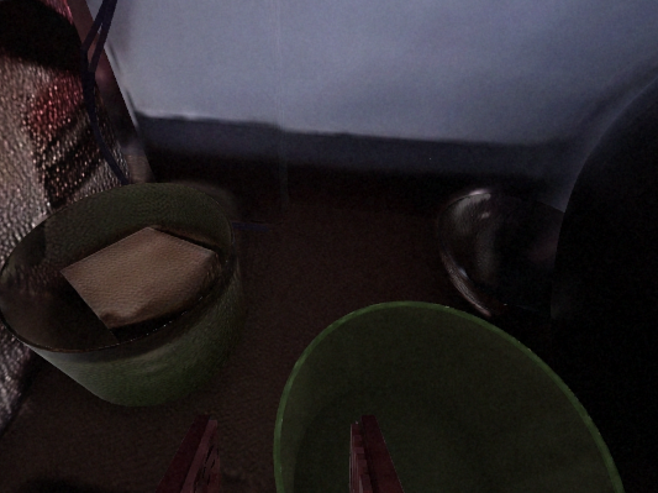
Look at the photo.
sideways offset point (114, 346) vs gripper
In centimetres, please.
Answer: 7.3 centimetres left
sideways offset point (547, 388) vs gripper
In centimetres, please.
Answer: 9.4 centimetres right
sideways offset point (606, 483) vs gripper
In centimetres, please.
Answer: 9.7 centimetres right
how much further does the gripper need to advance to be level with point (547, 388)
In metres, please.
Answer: ~0.032 metres
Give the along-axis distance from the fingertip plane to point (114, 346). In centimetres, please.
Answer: ~4.8 centimetres
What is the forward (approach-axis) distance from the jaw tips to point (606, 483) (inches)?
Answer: ~0.2 inches
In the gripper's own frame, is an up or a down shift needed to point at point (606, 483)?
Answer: down
